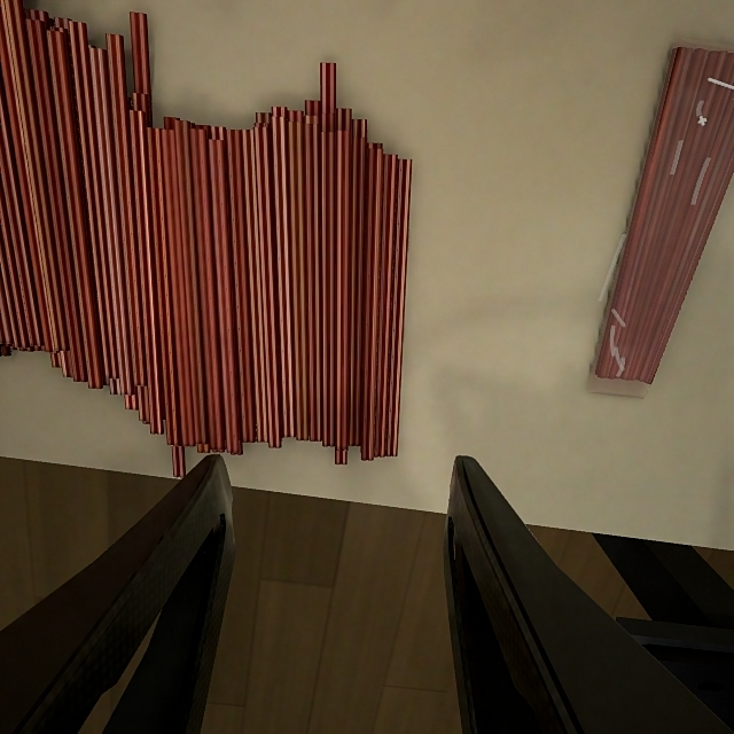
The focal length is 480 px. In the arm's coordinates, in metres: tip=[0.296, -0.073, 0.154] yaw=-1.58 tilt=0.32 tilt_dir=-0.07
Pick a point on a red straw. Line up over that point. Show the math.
Red straw: at (57, 45)
Spot straight below the gripper: (345, 343)
Gap right in the picture ≈ -0.096 m
Gap up in the picture ≈ 0.105 m
Picture right, in the arm's axes = (cos(yaw), sin(yaw)) = (cos(-1.58), sin(-1.58)) = (-0.009, -1.000)
Picture up, in the arm's axes = (-sin(yaw), cos(yaw)) = (1.000, -0.009)
Move = gap right × picture right + gap up × picture up = -0.096 × (-0.009, -1.000) + 0.105 × (1.000, -0.009) = (0.106, 0.095) m
New position = tip + move = (0.296, -0.073) + (0.106, 0.095) = (0.402, 0.022) m
Length of the move = √(0.106² + 0.095²) = 0.142 m
Already lined up (within 0.02 m)? 0.142 ≥ 0.02, so no
